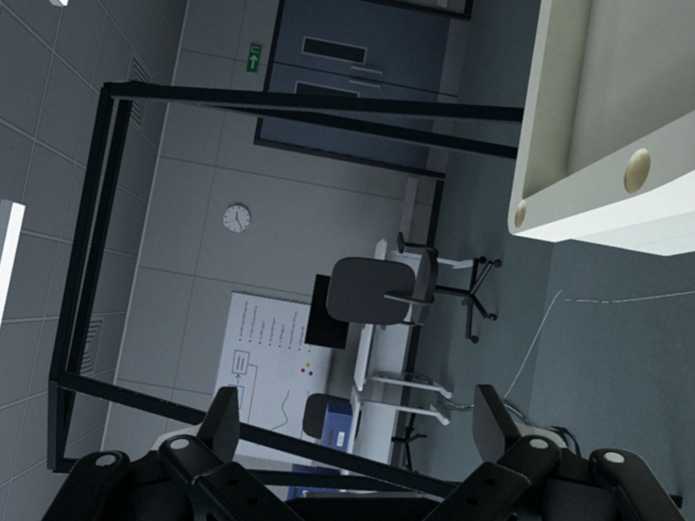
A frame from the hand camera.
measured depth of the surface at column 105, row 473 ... 13.9 cm
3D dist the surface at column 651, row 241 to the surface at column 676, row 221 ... 5.7 cm
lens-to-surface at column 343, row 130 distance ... 145.8 cm
